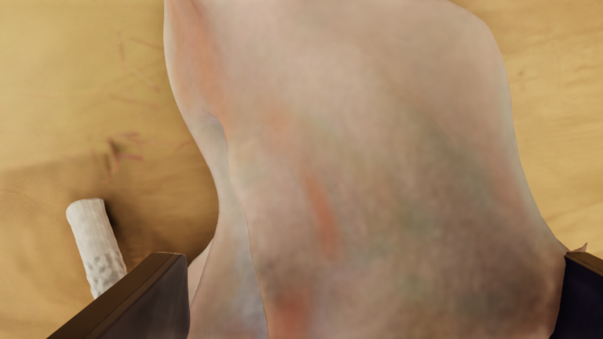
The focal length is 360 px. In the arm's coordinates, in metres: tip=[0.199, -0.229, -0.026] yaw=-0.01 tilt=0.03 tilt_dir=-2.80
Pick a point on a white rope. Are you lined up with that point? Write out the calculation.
White rope: at (85, 226)
Going straight down, the gripper lands at: (341, 214)
Error right in the image ~ -0.098 m
Error up in the image ~ -0.001 m
Image right, in the arm's axes = (cos(yaw), sin(yaw)) = (cos(-0.01), sin(-0.01)) = (1.000, -0.010)
Image up, in the arm's axes = (-sin(yaw), cos(yaw)) = (0.010, 1.000)
Move = error right * image right + error up * image up = -0.098 * (1.000, -0.010) + (-0.001) * (0.010, 1.000) = (-0.098, 0.000) m
Goal = tip + move = (0.199, -0.229) + (-0.098, 0.000) = (0.101, -0.229) m
Distance to move = sqrt((-0.098)**2 + 0.000**2) = 0.098 m
Lined up (within 0.02 m)? 0.098 >= 0.02, so no
